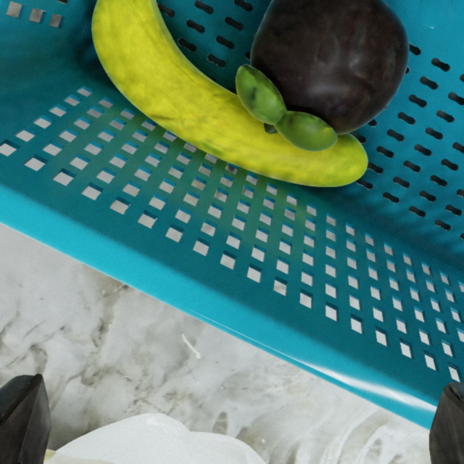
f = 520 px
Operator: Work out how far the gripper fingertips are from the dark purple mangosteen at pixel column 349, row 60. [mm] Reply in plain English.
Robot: Distance from the claw tips to the dark purple mangosteen at pixel column 349, row 60 is estimated at 135 millimetres.
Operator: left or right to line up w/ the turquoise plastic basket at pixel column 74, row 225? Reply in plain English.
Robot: To bring the tool in line with the turquoise plastic basket at pixel column 74, row 225, nudge it left.
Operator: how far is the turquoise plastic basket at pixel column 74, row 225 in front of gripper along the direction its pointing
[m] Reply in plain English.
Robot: The gripper's remaining advance to be level with the turquoise plastic basket at pixel column 74, row 225 is 0.069 metres.
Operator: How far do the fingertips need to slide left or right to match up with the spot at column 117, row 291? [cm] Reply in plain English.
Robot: Lining my fingers up with the spot at column 117, row 291 takes a sideways move of 7.1 centimetres left.
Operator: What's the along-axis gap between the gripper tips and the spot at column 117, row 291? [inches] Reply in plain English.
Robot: Along where the gripper points, the separation between its tips and the spot at column 117, row 291 is 6.1 inches.
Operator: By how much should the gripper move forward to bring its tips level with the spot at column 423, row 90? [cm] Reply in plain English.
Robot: Projected onto the approach axis, the distance from the fingertips to the spot at column 423, row 90 comes to 17.3 centimetres.
